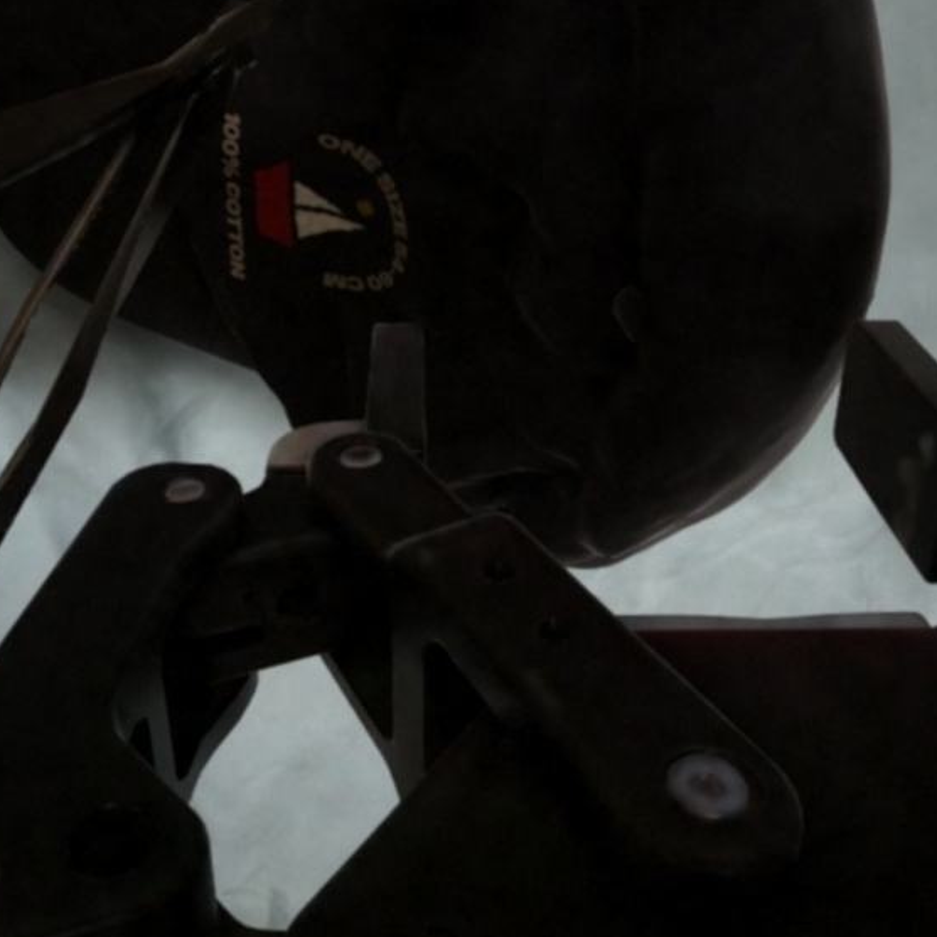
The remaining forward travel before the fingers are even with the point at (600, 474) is 6 cm.
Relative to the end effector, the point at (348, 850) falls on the left.
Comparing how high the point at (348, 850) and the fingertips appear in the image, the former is lower.
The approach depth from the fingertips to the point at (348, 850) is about 18 cm.
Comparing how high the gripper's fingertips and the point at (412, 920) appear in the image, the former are higher.
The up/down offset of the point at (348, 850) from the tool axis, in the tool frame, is 31 cm down.
